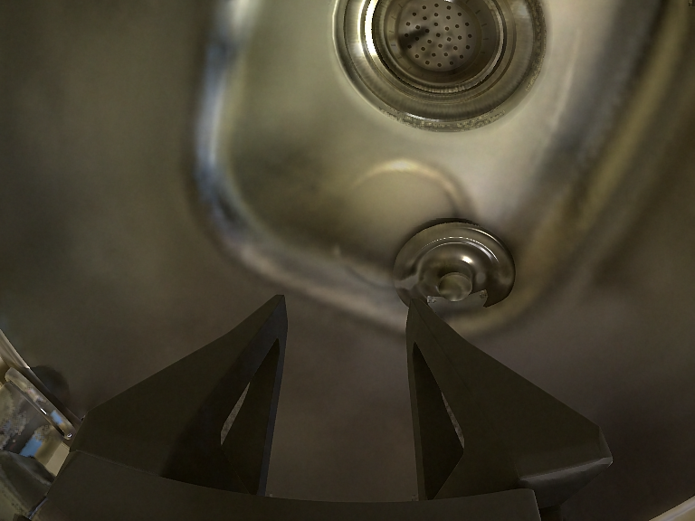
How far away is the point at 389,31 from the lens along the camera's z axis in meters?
0.197

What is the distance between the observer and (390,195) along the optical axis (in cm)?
22.5

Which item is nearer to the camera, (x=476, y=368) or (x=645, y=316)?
(x=476, y=368)

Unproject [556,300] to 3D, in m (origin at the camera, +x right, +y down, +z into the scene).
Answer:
(0.139, 0.027, 0.204)

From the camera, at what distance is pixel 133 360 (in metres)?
0.165

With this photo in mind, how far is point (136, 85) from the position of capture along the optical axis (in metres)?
0.146

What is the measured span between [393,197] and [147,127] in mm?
159

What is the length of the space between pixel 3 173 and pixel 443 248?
24.8 centimetres

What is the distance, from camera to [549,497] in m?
0.045

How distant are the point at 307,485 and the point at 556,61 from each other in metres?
0.270

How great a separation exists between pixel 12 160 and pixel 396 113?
0.666 ft

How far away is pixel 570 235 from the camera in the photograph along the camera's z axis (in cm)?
19.5

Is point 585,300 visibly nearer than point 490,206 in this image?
Yes

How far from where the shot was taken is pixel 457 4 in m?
0.188

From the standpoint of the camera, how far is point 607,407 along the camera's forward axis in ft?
0.424

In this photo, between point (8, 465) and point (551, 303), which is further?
point (551, 303)

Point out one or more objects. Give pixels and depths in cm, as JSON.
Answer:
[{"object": "sink strainer plug", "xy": [443, 266], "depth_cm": 23.4}]

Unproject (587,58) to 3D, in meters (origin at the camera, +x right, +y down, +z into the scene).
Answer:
(0.137, -0.115, 0.145)
